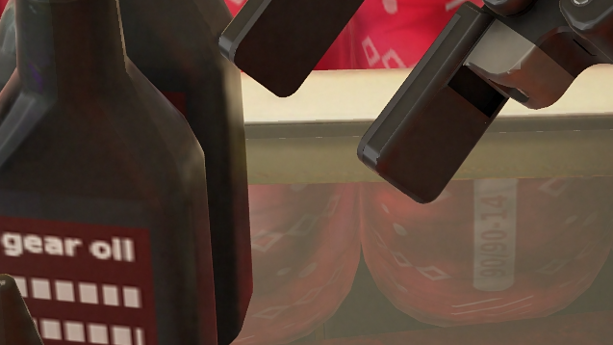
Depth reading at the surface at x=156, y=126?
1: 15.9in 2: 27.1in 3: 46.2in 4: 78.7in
2: 27.1in
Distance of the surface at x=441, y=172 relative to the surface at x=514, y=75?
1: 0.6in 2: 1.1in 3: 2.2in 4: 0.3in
2: 1.1in
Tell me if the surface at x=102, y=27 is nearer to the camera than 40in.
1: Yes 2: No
1: Yes
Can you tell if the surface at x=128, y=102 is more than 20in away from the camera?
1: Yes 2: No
1: Yes
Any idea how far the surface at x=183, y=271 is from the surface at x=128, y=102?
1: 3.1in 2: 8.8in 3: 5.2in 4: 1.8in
4: 1.8in
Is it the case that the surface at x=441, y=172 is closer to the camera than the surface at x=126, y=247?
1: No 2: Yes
2: Yes
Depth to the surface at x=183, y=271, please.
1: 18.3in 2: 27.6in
2: 27.6in
